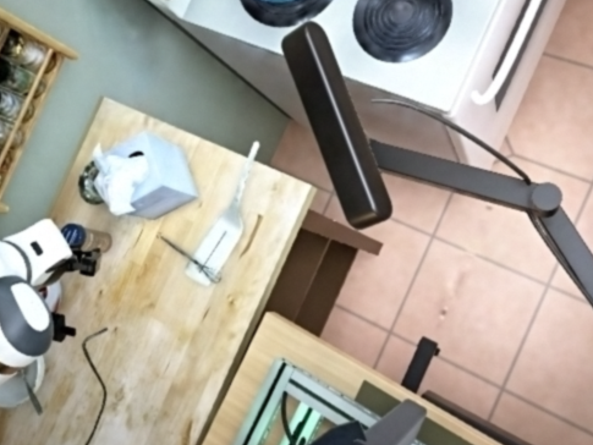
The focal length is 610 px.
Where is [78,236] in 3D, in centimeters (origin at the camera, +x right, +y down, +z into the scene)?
(-41.0, 2.6, 116.3)

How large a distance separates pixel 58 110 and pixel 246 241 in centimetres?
47.8

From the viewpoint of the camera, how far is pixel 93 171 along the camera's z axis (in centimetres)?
128.9

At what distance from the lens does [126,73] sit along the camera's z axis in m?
1.37

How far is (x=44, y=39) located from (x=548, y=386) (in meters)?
1.58

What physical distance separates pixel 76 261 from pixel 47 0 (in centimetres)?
50.3

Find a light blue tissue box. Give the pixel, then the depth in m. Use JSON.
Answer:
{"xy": [163, 158], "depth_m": 1.136}

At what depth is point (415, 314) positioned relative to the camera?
1925 mm

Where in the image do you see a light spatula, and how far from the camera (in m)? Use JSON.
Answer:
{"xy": [224, 228], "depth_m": 1.175}

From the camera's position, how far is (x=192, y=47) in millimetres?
1530

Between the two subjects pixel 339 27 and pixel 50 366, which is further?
pixel 50 366

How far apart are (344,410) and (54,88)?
0.82m

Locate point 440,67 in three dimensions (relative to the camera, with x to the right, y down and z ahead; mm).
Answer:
(256, -275, 1071)

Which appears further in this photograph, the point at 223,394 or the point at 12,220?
the point at 12,220

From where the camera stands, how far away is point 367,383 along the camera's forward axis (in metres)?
1.04

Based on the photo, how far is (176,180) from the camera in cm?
114.9

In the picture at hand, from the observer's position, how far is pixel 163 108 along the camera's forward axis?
152.9 cm

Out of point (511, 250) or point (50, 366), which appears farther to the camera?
point (511, 250)

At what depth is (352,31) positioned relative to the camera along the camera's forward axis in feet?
3.73
